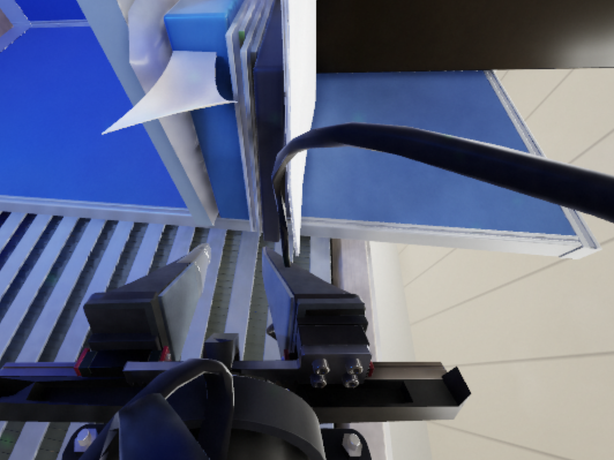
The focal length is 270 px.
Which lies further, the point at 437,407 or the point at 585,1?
the point at 585,1

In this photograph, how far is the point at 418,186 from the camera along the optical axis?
1.310 feet

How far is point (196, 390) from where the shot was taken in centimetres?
6.6

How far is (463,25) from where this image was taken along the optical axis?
48.0cm

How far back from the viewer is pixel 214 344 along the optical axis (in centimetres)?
8.2

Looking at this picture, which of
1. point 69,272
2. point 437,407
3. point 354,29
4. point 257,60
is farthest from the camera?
point 354,29

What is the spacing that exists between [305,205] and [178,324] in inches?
10.49

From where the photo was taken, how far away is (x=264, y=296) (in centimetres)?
35.2

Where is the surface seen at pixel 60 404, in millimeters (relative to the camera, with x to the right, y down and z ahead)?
(-84, 58, 78)

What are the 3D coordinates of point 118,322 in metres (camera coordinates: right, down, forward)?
(-0.075, 0.035, 0.092)

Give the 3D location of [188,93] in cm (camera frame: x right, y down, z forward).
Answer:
(-7.4, -8.4, 14.1)

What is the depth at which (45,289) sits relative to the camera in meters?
0.310

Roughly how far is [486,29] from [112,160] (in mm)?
657

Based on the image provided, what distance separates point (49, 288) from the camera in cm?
31.2

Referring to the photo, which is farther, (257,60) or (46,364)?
(257,60)

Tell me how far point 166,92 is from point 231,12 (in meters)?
0.063

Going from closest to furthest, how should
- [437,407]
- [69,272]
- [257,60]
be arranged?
[437,407] → [257,60] → [69,272]

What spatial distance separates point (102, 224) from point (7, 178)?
0.605 feet

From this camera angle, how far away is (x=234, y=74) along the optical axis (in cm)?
15.2

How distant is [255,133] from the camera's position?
190 mm

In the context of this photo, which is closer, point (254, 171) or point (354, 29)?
point (254, 171)

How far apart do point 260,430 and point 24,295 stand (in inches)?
17.25

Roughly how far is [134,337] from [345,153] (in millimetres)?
379
